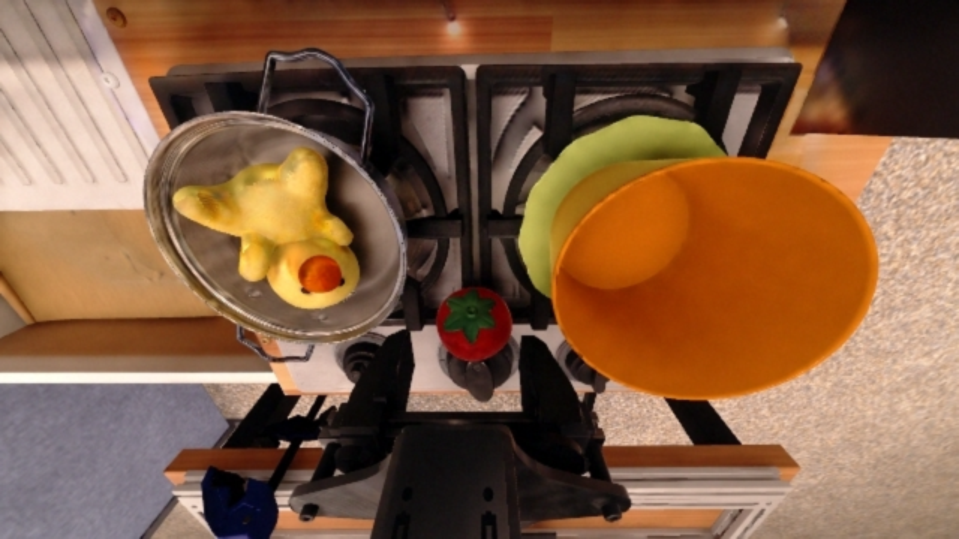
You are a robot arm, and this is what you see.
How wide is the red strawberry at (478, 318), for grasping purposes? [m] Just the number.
0.039

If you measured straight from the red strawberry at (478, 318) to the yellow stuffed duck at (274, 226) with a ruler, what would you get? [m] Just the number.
0.095

